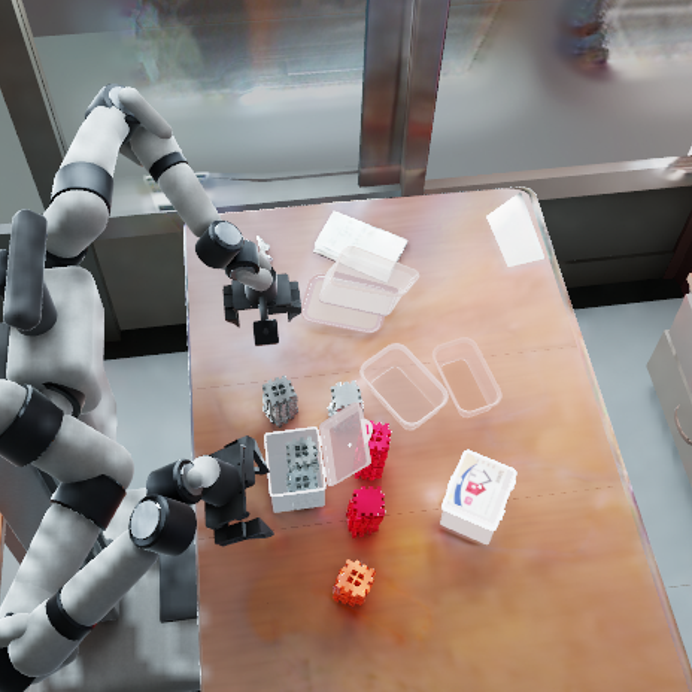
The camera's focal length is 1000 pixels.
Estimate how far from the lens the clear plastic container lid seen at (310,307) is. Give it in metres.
approximately 2.10 m

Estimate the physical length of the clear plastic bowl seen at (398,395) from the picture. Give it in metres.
approximately 0.17 m

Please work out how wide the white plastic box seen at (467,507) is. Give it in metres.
approximately 0.11 m

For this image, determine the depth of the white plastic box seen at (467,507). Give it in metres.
approximately 1.74 m

